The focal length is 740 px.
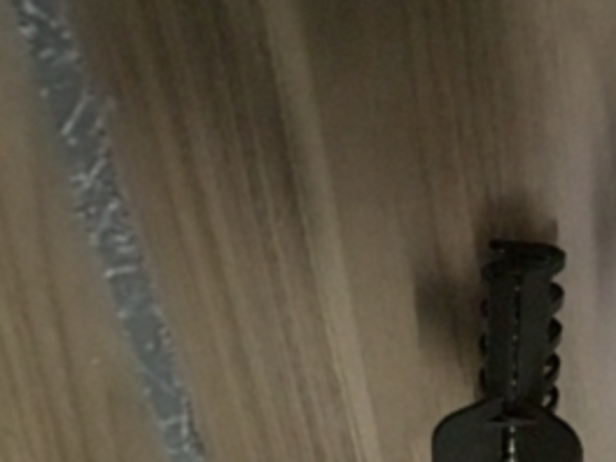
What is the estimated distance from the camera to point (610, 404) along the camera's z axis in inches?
9.54

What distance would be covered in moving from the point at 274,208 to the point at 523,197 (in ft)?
0.283

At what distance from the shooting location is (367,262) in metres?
0.257

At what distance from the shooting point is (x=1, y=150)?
294 millimetres

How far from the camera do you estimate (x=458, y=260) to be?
24.5 centimetres

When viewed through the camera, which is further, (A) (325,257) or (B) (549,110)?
(A) (325,257)

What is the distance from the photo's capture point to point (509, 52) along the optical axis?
21.6 centimetres

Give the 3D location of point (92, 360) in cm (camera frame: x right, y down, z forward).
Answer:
(-8.2, 5.2, 31.6)

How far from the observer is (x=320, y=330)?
10.78 inches

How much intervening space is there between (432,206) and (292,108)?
0.055m

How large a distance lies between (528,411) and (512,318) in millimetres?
29

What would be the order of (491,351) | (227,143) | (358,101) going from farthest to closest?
1. (227,143)
2. (358,101)
3. (491,351)

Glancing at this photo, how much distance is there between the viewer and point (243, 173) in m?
0.263

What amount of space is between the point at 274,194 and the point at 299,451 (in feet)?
0.349

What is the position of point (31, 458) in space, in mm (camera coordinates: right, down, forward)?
(-115, 99, 348)

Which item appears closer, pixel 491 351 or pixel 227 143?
pixel 491 351

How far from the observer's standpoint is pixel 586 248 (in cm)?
22.7
